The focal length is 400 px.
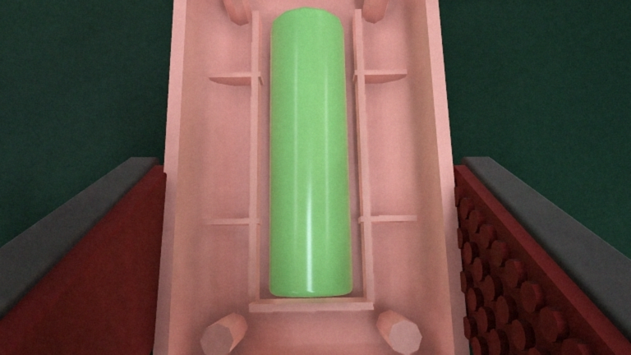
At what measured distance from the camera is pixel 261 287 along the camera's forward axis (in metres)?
0.073

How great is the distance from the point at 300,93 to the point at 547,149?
7.5 cm

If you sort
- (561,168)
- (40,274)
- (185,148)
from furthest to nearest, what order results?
1. (561,168)
2. (185,148)
3. (40,274)

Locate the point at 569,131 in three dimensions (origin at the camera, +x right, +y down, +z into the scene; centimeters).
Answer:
(6.8, -1.2, 10.7)

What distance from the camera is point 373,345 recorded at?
0.234ft

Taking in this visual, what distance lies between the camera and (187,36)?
0.070 metres

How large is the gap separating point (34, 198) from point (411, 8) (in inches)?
3.93

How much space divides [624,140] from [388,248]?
8.0 centimetres

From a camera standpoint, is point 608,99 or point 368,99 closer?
point 368,99

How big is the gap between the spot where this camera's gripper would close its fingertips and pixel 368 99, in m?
0.028

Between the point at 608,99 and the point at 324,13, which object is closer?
the point at 324,13

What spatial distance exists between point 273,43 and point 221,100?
0.051 feet

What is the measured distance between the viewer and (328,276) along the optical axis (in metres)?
0.061

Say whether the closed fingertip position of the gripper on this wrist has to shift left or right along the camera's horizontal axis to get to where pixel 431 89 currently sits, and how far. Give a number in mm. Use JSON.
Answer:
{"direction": "right", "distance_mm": 20}

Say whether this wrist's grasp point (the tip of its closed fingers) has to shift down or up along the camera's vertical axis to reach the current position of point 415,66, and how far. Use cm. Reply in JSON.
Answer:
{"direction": "up", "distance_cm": 2.8}

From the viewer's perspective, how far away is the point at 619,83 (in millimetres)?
110

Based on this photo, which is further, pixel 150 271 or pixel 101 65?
pixel 101 65

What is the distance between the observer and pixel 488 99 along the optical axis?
10.8cm

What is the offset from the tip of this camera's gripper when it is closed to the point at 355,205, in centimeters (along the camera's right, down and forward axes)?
(0.8, -0.2, 0.5)

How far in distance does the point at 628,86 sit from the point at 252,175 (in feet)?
0.351

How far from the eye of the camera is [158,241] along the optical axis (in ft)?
0.198

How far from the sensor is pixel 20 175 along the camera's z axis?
10.2 cm

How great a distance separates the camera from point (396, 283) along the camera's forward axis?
0.073 m

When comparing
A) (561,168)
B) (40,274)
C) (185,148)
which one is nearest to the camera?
(40,274)

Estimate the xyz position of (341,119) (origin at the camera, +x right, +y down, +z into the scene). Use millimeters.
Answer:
(4, -10, 69)

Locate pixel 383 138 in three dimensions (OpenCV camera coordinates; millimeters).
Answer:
(13, -8, 78)

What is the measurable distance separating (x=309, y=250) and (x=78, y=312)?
0.031m
